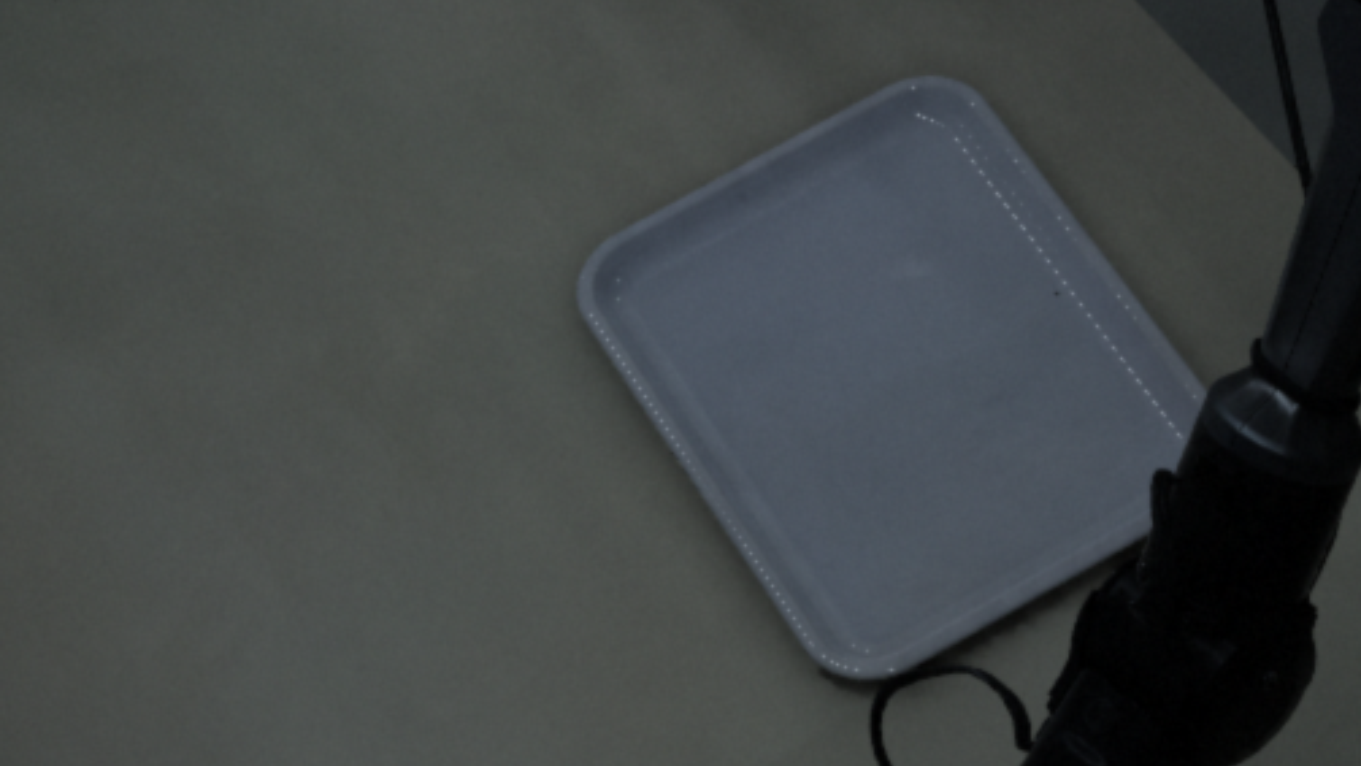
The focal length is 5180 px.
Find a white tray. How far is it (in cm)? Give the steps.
Position in the image: (980, 328)
Opposite edges: (706, 501), (1092, 243)
Size in the image = √((1092 - 706)² + (501 - 243)²) = 464 px
Physical size ≈ 19.6 cm
Distance from the camera = focal length × physical size / size in the image = 5180 × 19.6 / 464 = 218.8 cm
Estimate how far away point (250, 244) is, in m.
2.247
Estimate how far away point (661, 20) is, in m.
2.285
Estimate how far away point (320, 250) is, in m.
2.239
